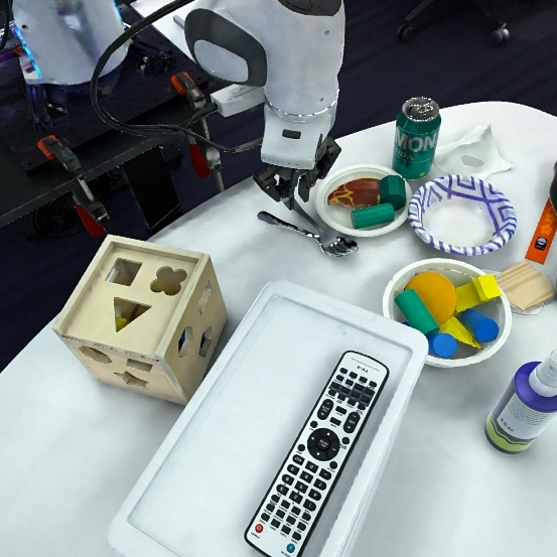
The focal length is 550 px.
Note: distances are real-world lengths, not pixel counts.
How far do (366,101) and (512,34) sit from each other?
0.75m

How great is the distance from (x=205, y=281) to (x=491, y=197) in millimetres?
449

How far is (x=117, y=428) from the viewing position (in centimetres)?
68.6

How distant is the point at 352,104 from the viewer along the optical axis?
215.8 centimetres

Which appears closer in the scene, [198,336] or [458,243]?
[198,336]

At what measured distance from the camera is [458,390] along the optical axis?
0.68 meters

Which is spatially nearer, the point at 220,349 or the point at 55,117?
the point at 220,349

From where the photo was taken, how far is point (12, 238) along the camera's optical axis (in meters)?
1.90

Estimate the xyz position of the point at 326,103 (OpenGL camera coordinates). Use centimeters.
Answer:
(5.5, 20.0, -62.1)

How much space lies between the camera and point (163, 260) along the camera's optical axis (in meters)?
0.67

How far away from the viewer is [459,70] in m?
2.22

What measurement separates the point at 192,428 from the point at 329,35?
0.42 meters

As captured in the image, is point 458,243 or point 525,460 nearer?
point 525,460

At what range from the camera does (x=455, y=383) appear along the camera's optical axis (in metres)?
0.68

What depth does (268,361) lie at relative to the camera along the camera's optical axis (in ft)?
1.93

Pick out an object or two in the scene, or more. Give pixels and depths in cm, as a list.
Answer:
- silver utensil (328, 239): 81.7 cm
- wooden shape sorter box (107, 353): 62.1 cm
- remote (336, 442): 50.4 cm
- clear plastic storage box (370, 496): 50.8 cm
- spray bottle (520, 421): 55.6 cm

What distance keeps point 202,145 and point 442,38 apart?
1.93 m

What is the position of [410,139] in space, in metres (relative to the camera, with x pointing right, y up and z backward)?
(0.195, 0.206, -0.808)
